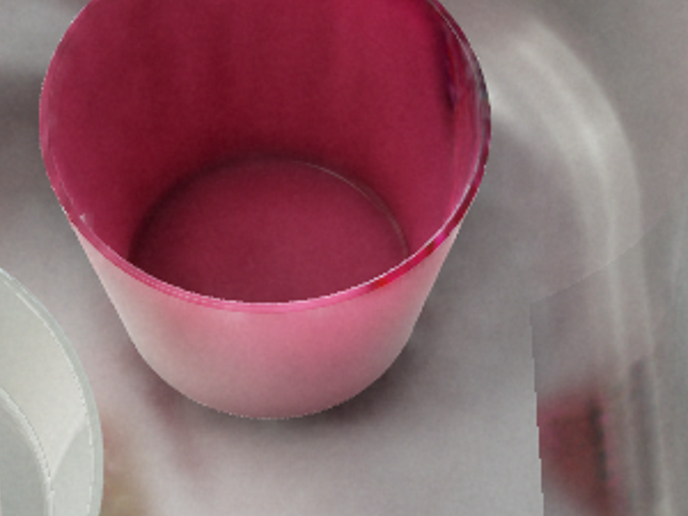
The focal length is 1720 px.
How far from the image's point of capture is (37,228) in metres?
0.419

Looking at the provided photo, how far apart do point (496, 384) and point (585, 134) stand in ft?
0.222

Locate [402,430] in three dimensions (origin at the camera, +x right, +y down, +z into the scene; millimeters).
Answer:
(13, 39, 397)

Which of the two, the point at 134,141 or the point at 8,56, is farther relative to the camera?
the point at 8,56

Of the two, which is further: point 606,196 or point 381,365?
point 606,196

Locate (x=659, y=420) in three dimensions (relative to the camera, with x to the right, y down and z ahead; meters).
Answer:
(0.070, 0.036, 0.385)

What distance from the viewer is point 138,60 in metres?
0.380

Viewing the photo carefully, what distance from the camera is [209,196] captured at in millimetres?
420

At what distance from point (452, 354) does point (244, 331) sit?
85 millimetres

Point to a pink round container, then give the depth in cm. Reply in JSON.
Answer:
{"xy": [276, 108], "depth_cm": 41.2}

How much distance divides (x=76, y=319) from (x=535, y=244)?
11.2cm

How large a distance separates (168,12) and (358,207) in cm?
7.4

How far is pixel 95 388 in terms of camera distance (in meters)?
0.400

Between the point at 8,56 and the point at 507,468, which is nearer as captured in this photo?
the point at 507,468

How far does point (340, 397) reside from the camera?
15.41 inches

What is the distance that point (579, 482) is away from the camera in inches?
15.40

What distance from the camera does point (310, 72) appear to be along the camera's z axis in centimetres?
39.9

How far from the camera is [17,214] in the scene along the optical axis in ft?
1.381
